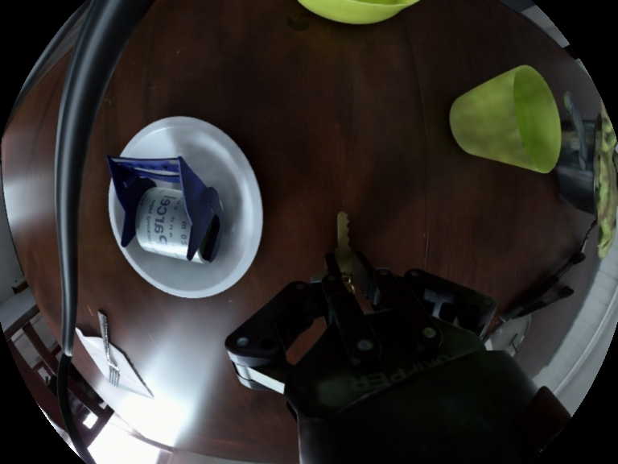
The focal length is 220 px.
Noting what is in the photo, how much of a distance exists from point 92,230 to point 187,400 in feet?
1.009

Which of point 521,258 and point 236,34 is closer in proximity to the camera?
point 236,34

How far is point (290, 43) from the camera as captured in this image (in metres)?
0.132

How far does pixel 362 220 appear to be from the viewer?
0.179 metres

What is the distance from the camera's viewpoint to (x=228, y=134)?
15.3 cm

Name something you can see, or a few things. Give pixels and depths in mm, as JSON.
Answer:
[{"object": "tape dispenser", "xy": [194, 228], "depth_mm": 115}, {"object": "key", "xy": [342, 251], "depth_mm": 165}, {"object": "fork", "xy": [103, 322], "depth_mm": 202}, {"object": "light green cup", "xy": [508, 118], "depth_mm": 81}, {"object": "white napkin", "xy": [133, 382], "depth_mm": 251}, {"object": "kitchen utensils", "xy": [529, 300], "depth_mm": 210}]

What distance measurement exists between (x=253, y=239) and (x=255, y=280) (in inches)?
2.44

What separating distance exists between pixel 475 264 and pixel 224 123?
0.938ft

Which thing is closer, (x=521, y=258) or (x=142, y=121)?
(x=142, y=121)

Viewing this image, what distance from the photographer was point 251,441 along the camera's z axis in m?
0.316

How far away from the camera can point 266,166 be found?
16.3 centimetres

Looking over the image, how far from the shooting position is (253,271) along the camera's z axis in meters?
0.189

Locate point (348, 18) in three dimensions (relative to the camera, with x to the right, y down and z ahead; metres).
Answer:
(0.030, -0.163, 0.112)

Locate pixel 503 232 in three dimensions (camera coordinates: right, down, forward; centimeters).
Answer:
(22.8, 0.0, 19.0)

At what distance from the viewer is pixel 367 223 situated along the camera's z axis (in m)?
0.180

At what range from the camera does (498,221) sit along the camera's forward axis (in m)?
0.185

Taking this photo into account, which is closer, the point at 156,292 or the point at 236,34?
the point at 236,34

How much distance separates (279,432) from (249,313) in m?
0.317
